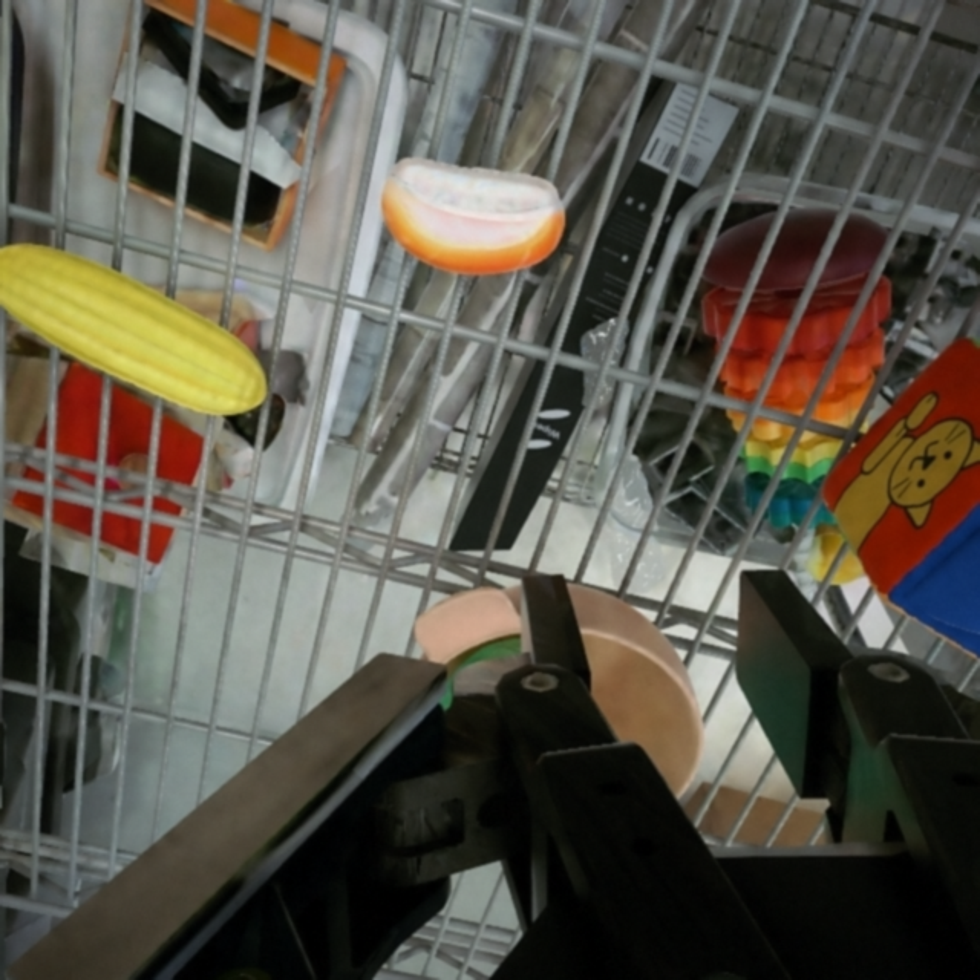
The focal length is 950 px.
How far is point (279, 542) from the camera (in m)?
0.403
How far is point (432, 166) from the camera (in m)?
0.301
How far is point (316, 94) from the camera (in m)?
0.310
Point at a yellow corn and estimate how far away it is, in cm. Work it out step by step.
Location: (126, 349)
Edge pixels: (107, 373), (150, 288)
Span in the image = sqrt((150 - 107)^2 + (373 - 288)^2) = 95 px
Real span: about 3.3 cm
Depth = focal length * real span / span in the image = 950 * 3.3 / 95 = 33.0 cm
